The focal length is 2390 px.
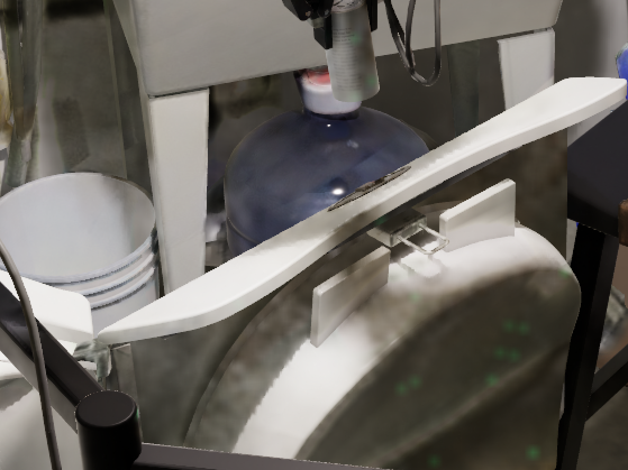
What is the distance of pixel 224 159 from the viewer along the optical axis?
352.6cm

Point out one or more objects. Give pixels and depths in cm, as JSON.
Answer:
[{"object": "salt container", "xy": [355, 65], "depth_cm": 203.9}]

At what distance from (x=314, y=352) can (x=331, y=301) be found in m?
0.052

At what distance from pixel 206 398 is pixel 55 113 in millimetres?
1370

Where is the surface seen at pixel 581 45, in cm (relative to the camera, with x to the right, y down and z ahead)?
(39.8, -28.3, 355.0)

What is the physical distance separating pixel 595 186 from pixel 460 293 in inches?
14.72

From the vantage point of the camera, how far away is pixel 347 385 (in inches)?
81.09

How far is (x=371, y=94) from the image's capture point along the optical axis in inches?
81.03

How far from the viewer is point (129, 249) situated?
331.3 cm

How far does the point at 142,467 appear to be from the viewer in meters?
1.150

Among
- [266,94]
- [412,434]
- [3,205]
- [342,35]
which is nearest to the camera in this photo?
[342,35]

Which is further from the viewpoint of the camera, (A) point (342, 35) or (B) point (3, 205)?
(B) point (3, 205)

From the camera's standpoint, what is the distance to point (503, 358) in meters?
2.248

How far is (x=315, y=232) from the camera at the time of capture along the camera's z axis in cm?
203.8

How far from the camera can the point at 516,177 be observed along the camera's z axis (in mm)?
2307

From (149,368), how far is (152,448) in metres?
0.912

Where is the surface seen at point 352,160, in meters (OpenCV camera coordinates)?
(0.048, -0.092, 2.976)
